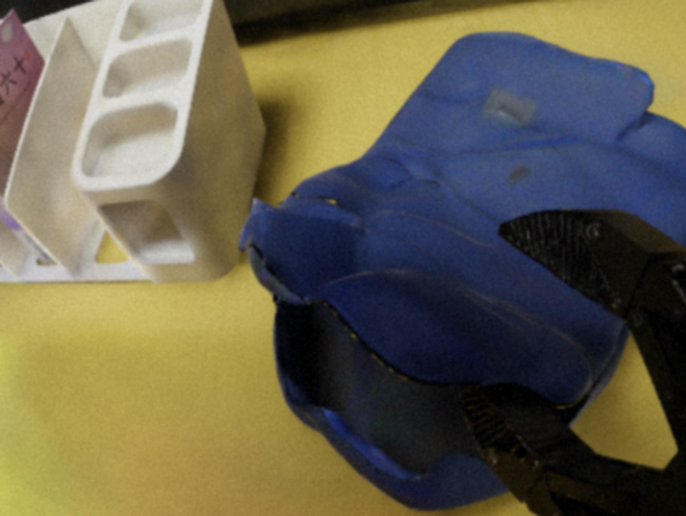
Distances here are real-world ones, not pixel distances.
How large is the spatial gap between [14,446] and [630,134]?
616 millimetres

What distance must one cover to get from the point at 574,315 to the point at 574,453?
0.119 meters

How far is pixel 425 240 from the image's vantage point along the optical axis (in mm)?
337

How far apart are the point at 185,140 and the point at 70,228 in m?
0.215

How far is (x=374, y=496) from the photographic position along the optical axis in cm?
35.9

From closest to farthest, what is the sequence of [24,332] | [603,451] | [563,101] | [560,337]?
[560,337], [603,451], [563,101], [24,332]

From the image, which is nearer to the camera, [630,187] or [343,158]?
[630,187]

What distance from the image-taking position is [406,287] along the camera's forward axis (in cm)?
24.8

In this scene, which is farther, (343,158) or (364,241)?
(343,158)

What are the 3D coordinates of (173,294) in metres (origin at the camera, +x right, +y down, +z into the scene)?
(-0.158, 0.037, 0.493)

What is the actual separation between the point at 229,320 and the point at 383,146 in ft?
0.657

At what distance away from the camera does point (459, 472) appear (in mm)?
295

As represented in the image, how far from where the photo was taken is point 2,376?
475mm

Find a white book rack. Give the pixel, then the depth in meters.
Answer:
(127, 87), 0.468 meters

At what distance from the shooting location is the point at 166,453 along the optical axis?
405 millimetres

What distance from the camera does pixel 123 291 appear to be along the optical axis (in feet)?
1.664

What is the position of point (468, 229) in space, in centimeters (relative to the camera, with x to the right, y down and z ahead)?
(8.9, -1.9, 38.0)

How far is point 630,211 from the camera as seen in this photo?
0.373 meters
